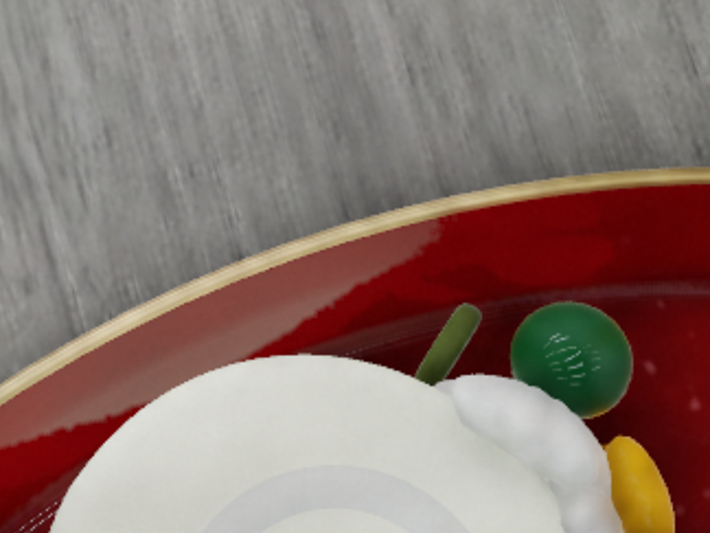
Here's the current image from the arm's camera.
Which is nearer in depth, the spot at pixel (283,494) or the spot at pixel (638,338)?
the spot at pixel (283,494)
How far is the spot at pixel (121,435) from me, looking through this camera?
0.145 meters
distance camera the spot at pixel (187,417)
0.146 meters
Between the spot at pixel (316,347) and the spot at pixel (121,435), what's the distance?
0.041 meters
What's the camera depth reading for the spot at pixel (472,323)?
0.155 meters
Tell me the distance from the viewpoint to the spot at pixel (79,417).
0.168 meters
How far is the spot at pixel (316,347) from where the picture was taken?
0.181 meters
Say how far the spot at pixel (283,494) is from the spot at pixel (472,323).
0.029 meters
